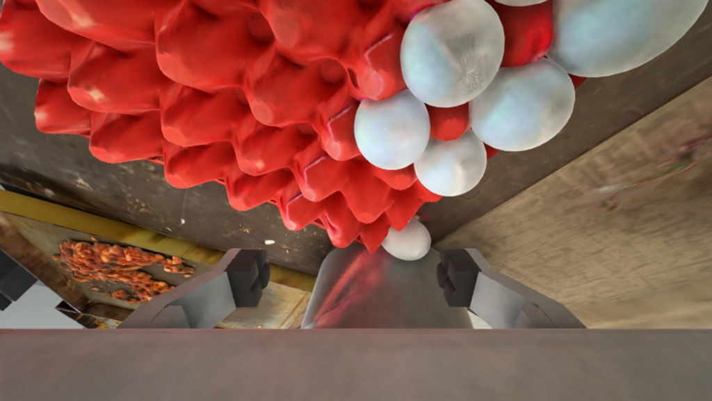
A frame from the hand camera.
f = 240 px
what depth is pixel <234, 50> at Approximately 13.4 centimetres
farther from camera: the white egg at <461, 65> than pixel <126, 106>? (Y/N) N
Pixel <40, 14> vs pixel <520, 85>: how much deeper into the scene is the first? Approximately 2.6 centimetres
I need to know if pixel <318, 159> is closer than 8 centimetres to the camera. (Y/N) N
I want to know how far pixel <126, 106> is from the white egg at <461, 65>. Approximately 19.1 centimetres
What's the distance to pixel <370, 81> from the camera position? Approximately 11.6 centimetres
